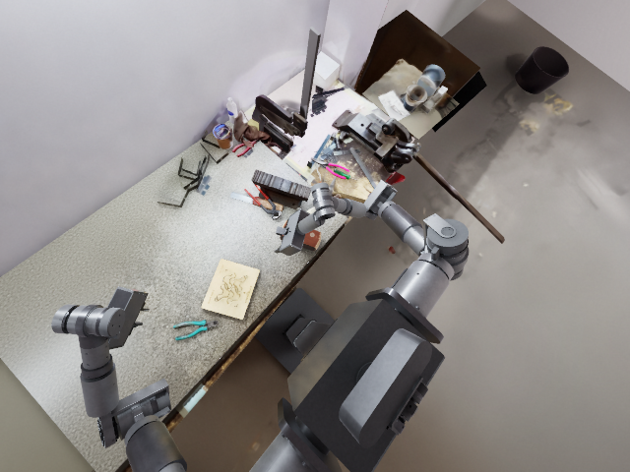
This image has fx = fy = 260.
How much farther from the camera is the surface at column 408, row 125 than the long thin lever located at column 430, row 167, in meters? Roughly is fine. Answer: 0.3 m
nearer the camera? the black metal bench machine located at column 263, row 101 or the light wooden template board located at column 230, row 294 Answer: the light wooden template board
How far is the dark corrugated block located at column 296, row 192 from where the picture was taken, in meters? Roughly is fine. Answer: 1.1 m
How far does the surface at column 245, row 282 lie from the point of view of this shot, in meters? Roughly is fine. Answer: 1.1 m
